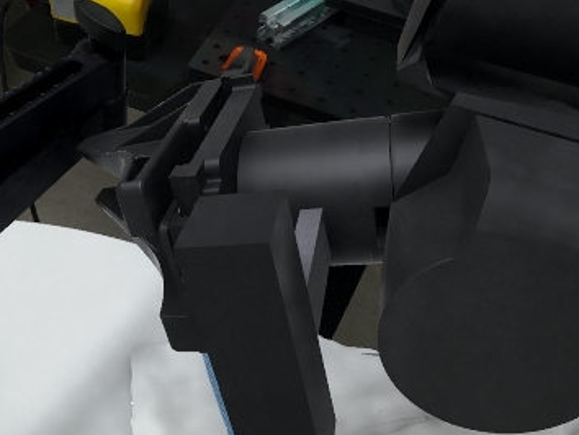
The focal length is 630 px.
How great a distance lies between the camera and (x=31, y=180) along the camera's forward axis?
0.290 meters

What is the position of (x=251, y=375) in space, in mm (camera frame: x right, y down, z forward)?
(-11, 43, 176)

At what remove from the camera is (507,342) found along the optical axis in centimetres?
16.3

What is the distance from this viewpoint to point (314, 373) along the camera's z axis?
7.48 inches

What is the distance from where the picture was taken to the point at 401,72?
0.209m

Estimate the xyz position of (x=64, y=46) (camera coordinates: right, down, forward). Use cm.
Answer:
(-19.0, -14.5, 50.6)

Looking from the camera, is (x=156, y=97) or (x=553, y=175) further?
(x=156, y=97)

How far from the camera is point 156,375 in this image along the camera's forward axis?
0.451m

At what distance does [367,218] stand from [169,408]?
0.265 metres

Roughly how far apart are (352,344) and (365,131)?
3.754 feet

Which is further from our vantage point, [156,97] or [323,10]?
[323,10]

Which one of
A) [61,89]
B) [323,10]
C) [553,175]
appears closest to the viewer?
[553,175]

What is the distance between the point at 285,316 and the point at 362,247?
7.7 centimetres

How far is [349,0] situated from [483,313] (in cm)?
44.2

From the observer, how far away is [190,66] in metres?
0.500

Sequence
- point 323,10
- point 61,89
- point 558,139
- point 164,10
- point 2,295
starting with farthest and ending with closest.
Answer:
point 323,10 > point 164,10 > point 2,295 > point 61,89 > point 558,139

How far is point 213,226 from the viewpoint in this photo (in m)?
0.161

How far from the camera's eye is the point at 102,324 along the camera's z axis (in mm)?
480

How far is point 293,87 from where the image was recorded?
19.90 inches

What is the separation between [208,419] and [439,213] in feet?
1.002

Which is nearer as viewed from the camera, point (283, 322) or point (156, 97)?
point (283, 322)

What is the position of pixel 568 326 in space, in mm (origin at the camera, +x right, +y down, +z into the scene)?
(64, 25, 157)

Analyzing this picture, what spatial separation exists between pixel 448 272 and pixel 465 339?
0.066ft
